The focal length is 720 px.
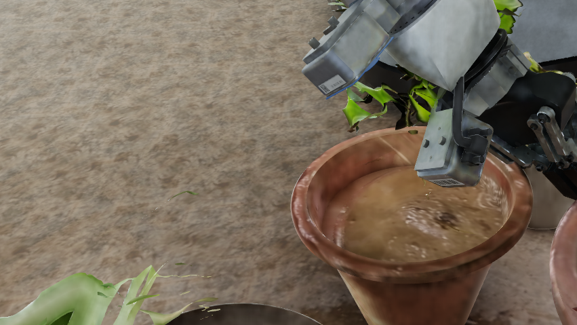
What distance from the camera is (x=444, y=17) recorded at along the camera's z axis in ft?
1.387

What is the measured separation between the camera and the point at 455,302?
24.94 inches

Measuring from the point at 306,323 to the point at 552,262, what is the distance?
0.560 ft

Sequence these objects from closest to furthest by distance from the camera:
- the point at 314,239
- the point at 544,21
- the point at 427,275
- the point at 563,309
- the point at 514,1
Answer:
the point at 563,309 < the point at 514,1 < the point at 427,275 < the point at 314,239 < the point at 544,21

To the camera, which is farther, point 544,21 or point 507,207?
point 544,21

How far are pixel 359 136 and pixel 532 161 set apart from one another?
255mm

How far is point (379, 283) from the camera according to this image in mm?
609

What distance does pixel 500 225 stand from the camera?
2.105 feet

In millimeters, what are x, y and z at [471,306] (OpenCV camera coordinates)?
(174, 136, 675)

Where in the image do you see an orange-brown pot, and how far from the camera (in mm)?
[428, 281], 563 mm

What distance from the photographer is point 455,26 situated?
16.72 inches

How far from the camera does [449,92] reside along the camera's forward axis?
1.562 feet

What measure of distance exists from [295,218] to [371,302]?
103mm

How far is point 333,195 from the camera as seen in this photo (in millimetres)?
710

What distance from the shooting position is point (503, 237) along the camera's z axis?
57.9 cm

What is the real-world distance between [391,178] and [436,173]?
0.273 m

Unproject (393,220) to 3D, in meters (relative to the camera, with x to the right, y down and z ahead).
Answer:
(0.098, 0.054, 0.663)

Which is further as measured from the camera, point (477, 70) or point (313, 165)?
point (313, 165)
